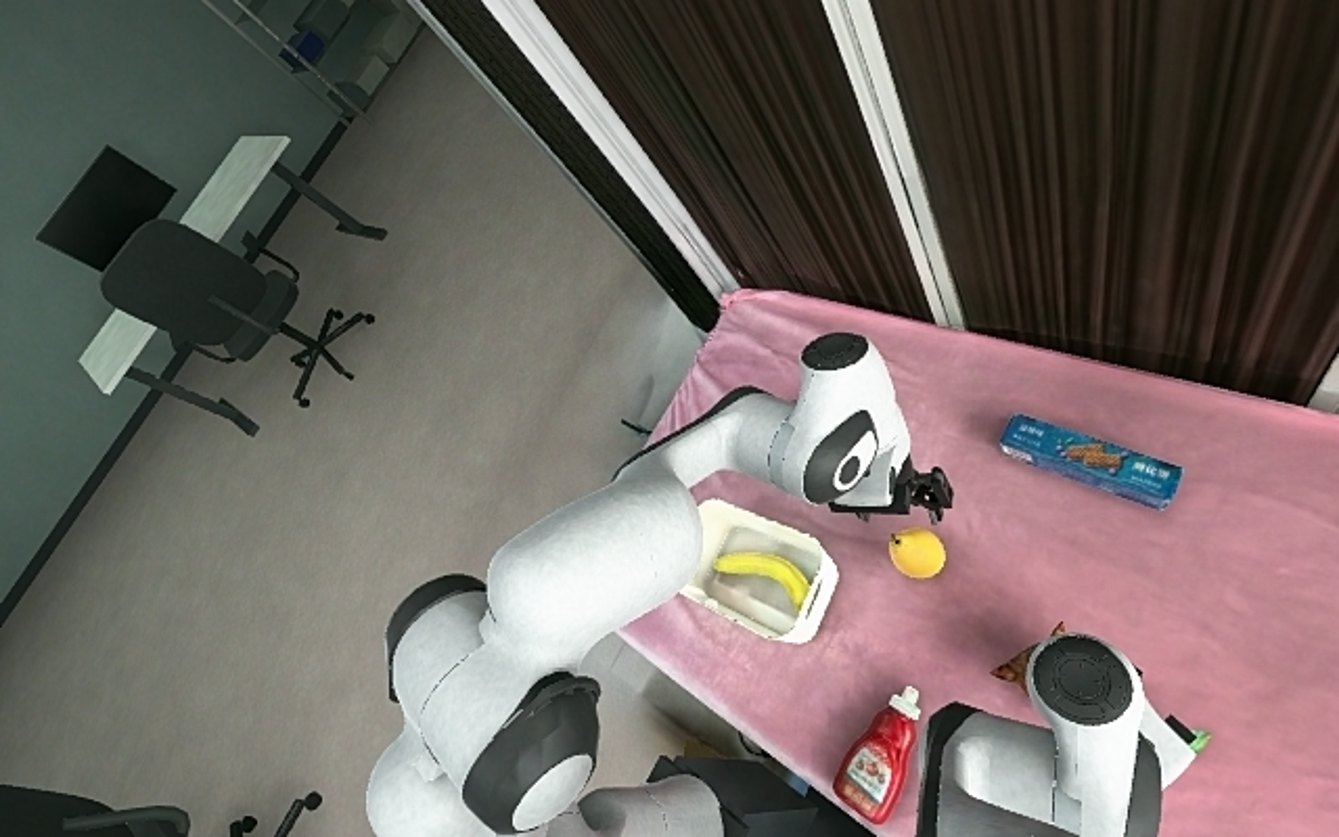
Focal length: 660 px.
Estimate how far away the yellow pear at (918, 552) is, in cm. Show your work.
Actual span ≈ 7.7 cm
Edges: (891, 552), (943, 552)
Span in pixels = 943 − 891 = 52 px
Depth = focal length × actual span ÷ span in pixels = 660 × 7.7 ÷ 52 = 97.7 cm
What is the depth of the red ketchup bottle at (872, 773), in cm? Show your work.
Actual span ≈ 13.7 cm
Edges: (855, 809), (903, 713)
Span in pixels = √((903 − 855)² + (809 − 713)²) = 107 px
Depth = focal length × actual span ÷ span in pixels = 660 × 13.7 ÷ 107 = 84.5 cm
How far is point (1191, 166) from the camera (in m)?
0.71
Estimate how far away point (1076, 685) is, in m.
0.53
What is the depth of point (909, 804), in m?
0.87
